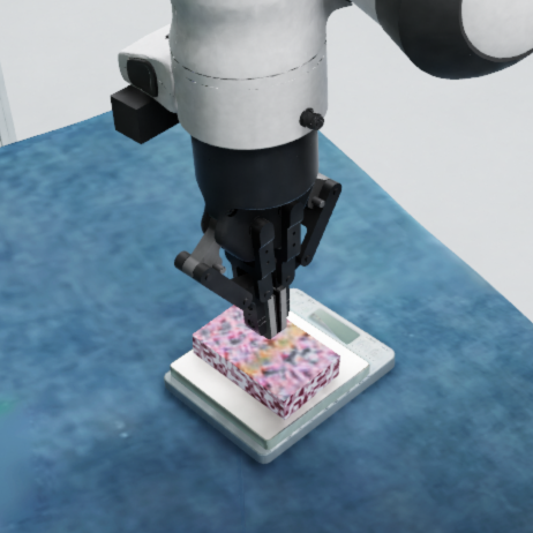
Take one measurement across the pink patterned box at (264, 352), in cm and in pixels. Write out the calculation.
Real size ~ 9.2 cm
Edge pixels: (216, 317), (318, 392)
Size in the image = sqrt((318 - 216)**2 + (392 - 317)**2) = 127 px
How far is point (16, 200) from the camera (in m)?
1.04
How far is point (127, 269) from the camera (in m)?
0.95
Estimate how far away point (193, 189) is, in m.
1.03
